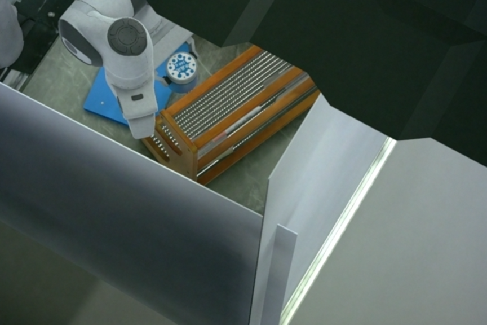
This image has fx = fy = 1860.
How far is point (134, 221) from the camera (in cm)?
337.5
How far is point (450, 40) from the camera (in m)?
1.862
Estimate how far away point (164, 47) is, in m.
3.709
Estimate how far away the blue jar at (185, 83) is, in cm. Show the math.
Actual span ≈ 6.0 cm
Opposite edges: (169, 88), (197, 80)
Apparent span = sqrt((197 - 169)^2 + (88 - 80)^2) = 29 px
Depth = focal length * actual span / apparent span = 1860 * 6.0 / 29 = 384.8 cm
